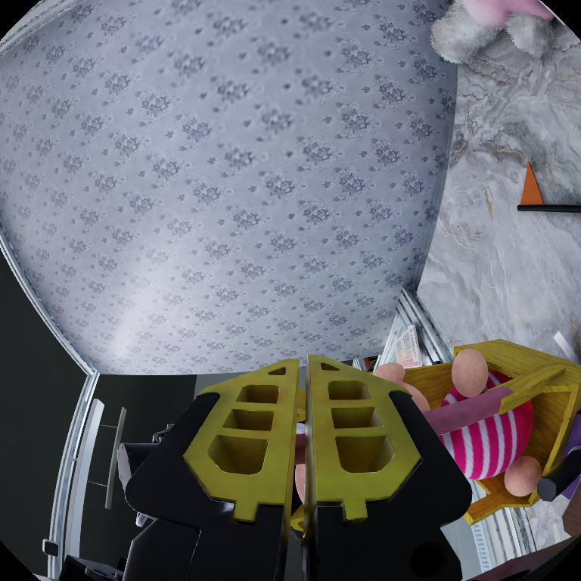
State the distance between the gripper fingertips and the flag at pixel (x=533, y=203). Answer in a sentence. The gap between the jaw tips and the flag at pixel (x=533, y=203) is about 32.5 cm.
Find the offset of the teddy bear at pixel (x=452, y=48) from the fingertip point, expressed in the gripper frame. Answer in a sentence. My fingers reach the teddy bear at pixel (x=452, y=48) once I move 19.2 cm right, 24.3 cm up and 26.7 cm forward.
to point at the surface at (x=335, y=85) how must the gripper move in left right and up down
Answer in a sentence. To aim the arm at the surface at (x=335, y=85), jog it 4.6 cm right and 18.4 cm up.
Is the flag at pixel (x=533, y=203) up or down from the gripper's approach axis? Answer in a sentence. For pointing at the flag at pixel (x=533, y=203), the required vertical shift in the gripper frame is up.
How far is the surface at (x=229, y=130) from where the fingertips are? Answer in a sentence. The surface at (x=229, y=130) is located 39.9 cm from the end effector's fingertips.
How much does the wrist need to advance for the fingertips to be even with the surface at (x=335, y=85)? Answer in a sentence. The fingertips would draw even with the surface at (x=335, y=85) after a forward move of 37.9 cm.
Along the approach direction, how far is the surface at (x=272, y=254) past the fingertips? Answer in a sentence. The forward distance from the fingertips along the gripper's axis to the surface at (x=272, y=254) is 41.1 cm.
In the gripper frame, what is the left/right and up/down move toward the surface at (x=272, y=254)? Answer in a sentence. The sideways and vertical offset from the gripper's axis to the surface at (x=272, y=254) is 6.2 cm left and 13.4 cm down.
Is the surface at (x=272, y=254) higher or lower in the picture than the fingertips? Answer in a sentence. The surface at (x=272, y=254) is higher in the picture.
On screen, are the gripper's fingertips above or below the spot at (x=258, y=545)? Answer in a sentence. In the 2D image, the gripper's fingertips are above the spot at (x=258, y=545).
